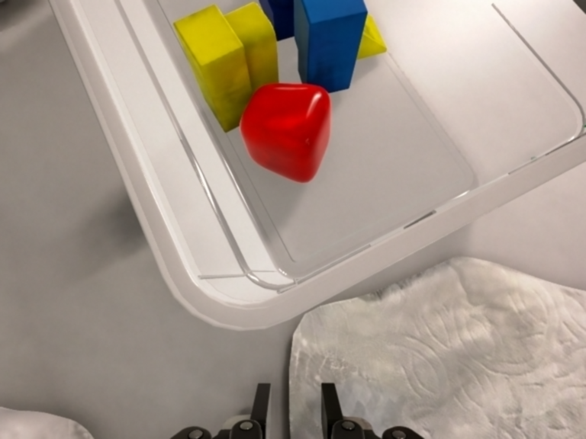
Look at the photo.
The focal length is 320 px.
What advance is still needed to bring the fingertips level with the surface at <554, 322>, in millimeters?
7

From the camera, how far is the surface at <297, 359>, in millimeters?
179

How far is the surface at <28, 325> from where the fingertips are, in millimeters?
162

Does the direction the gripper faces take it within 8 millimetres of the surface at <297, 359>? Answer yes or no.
No.

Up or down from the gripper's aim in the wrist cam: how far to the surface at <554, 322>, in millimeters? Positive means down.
-40

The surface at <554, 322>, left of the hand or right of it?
right

